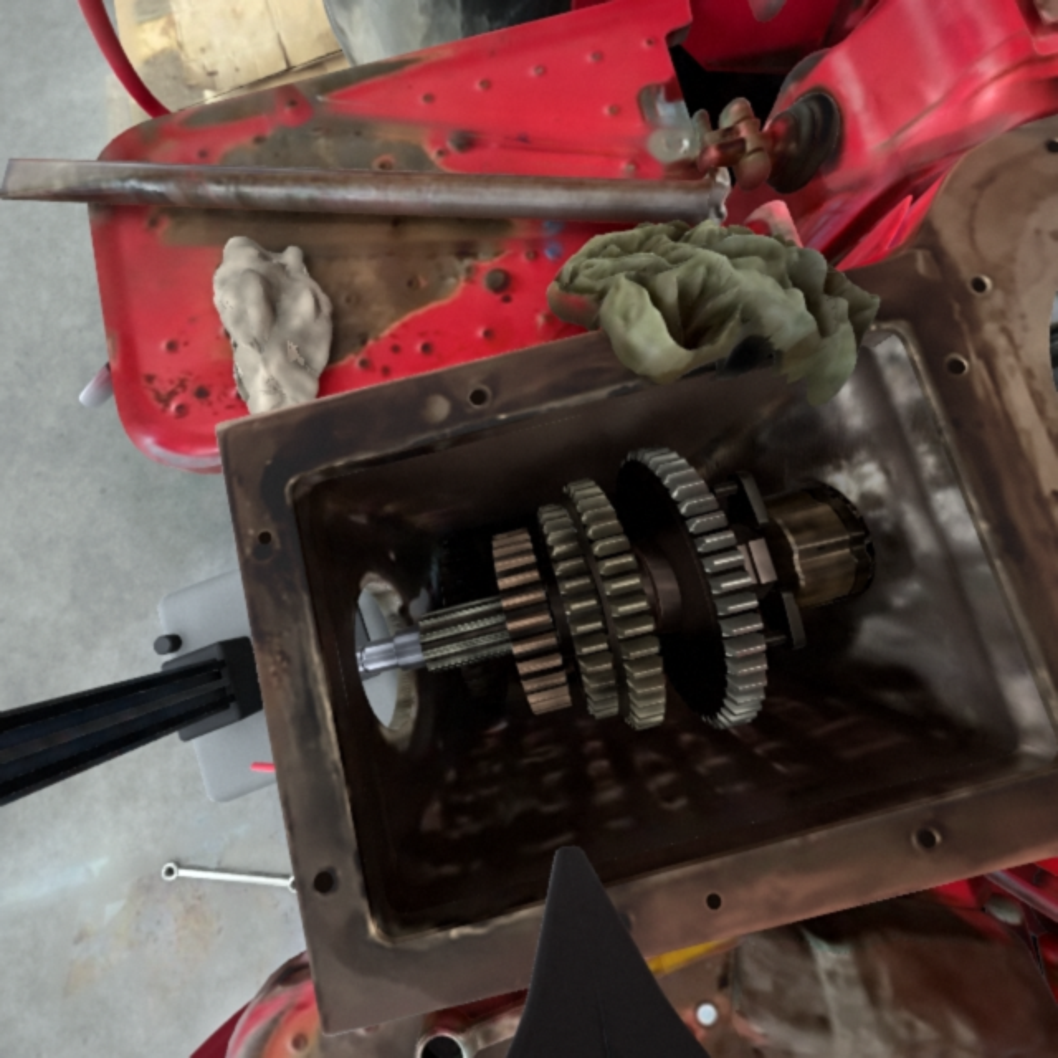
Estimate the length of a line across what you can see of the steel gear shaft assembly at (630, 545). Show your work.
Real size ≈ 17.4 cm
Opposite edges: (591, 713), (654, 444)
Size in the image = sqrt((654 - 591)^2 + (713 - 444)^2) = 276 px
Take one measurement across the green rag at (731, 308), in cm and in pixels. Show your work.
Real size ≈ 15.6 cm
Opposite edges: (552, 282), (867, 329)
Size in the image = sqrt((867 - 552)^2 + (329 - 282)^2) = 318 px
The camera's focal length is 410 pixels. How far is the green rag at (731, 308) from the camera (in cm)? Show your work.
Depth = focal length * real size / size in the image = 410 * 15.6 / 318 = 20.1 cm
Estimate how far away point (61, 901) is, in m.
1.005
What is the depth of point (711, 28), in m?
0.329
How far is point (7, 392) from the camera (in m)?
1.163
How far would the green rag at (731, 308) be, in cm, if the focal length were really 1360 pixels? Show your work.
Depth = focal length * real size / size in the image = 1360 * 15.6 / 318 = 66.7 cm
